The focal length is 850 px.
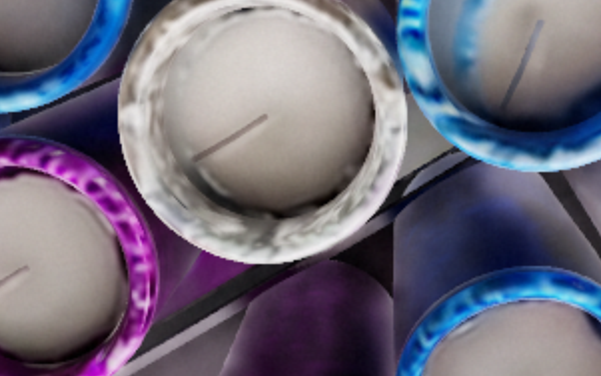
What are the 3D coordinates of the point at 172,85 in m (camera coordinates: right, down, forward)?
(-0.024, -0.019, 0.163)

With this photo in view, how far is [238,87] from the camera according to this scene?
0.530 feet

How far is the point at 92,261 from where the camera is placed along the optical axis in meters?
0.166

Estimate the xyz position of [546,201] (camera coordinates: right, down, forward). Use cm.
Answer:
(6.0, 0.3, 20.6)

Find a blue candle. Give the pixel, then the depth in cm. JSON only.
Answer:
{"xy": [488, 267], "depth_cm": 16.1}

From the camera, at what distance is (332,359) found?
0.203 metres

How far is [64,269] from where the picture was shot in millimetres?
167

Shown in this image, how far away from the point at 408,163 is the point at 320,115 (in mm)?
73

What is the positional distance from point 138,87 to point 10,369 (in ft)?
0.206

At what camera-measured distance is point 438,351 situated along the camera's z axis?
16.6cm

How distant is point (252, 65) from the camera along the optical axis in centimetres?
16.0

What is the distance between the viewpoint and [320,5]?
14.5 cm

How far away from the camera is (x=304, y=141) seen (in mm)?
163

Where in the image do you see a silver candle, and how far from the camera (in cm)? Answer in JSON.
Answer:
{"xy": [252, 125], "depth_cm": 16.2}

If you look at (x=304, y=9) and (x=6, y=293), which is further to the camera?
(x=6, y=293)

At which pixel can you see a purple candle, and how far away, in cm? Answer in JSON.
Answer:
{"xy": [36, 273], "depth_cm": 16.8}

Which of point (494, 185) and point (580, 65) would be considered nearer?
point (580, 65)

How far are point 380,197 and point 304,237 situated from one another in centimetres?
1.6

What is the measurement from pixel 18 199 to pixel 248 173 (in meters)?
0.043
